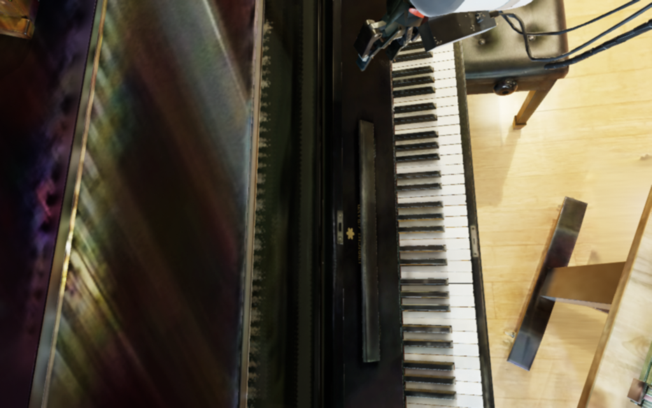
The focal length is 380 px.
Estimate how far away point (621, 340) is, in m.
0.71
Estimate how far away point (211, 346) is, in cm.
29.6
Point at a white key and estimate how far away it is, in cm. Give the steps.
Location: (463, 373)
Opposite edges: (405, 368), (480, 376)
Size in pixels = sqrt((480 - 405)^2 + (376 - 368)^2) = 75 px
Physical size ≈ 14.6 cm
Depth = focal length * physical size / size in pixels = 380 * 14.6 / 75 = 74.0 cm
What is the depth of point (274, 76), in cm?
53.6
